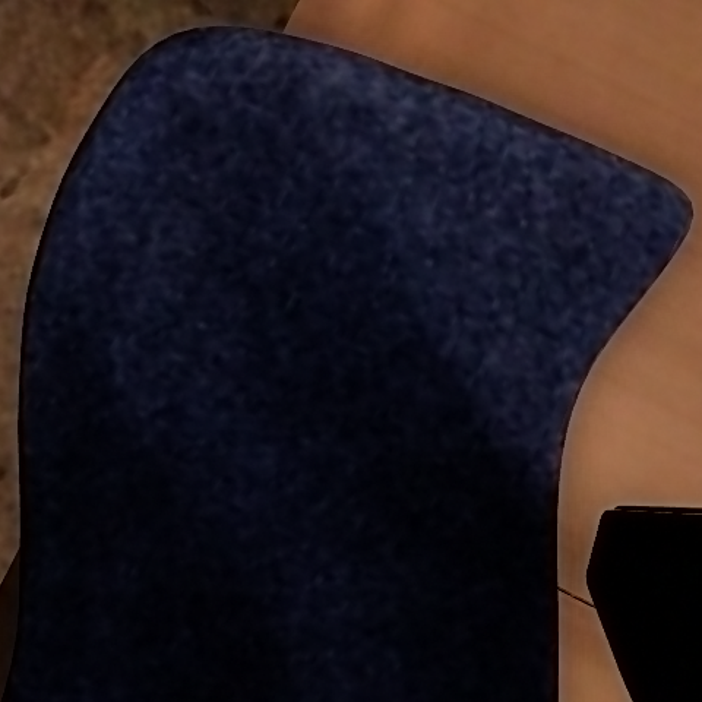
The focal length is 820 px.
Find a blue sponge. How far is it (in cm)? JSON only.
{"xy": [383, 435], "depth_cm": 10.0}
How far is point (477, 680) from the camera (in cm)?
9.8
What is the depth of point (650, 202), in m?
0.101
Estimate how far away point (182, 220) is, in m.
0.101
